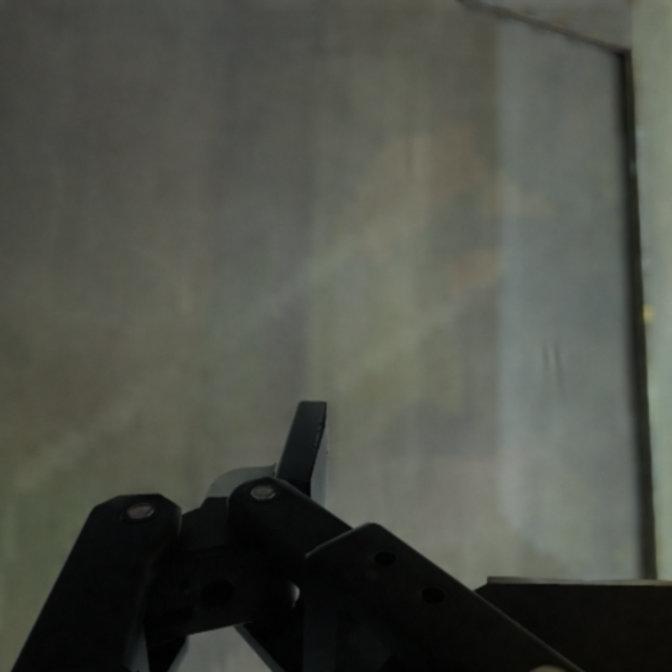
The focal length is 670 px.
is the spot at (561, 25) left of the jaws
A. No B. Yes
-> A
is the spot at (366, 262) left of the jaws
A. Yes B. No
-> A
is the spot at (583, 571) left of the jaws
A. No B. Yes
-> A
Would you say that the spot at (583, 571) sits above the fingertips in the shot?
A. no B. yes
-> A
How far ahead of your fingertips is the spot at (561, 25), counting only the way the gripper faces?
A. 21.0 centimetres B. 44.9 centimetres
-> A
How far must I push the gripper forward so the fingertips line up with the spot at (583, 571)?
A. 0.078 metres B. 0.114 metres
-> A
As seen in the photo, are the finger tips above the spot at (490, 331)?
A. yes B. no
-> B
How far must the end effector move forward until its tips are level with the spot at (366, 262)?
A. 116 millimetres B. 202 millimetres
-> A
